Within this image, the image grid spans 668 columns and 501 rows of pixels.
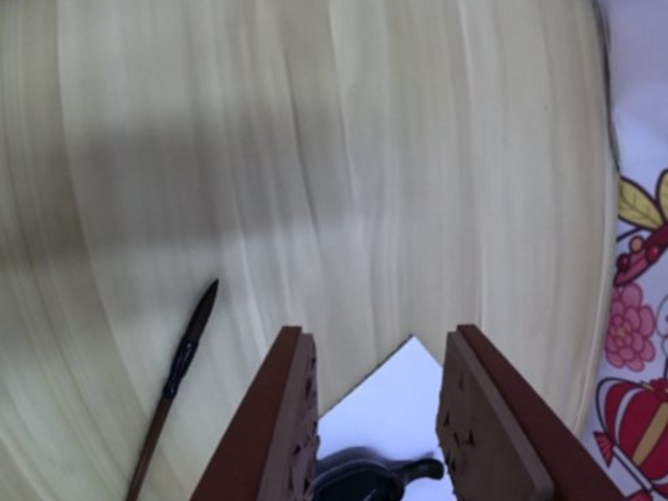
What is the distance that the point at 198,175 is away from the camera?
17.5 cm

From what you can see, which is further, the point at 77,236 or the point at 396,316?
the point at 396,316

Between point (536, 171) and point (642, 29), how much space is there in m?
0.145

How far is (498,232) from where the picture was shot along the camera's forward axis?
226 mm

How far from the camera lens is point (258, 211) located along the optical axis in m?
0.186

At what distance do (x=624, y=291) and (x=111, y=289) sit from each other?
373 millimetres

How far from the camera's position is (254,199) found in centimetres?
18.4

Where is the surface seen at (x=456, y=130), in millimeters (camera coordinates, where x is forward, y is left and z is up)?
(205, -69, 69)

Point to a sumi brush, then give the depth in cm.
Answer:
[185, 360], 18.0 cm

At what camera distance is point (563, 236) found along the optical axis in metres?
0.243

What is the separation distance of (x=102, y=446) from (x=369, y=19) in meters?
0.291

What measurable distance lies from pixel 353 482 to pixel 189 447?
0.113 metres

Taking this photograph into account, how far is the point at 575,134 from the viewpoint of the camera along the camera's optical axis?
229 mm

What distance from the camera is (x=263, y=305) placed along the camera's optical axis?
196mm

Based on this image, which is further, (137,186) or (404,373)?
(404,373)

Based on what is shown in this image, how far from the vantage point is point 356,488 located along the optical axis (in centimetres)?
23.1

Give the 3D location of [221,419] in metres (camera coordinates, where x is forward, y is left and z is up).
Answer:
(0.203, 0.067, -0.098)
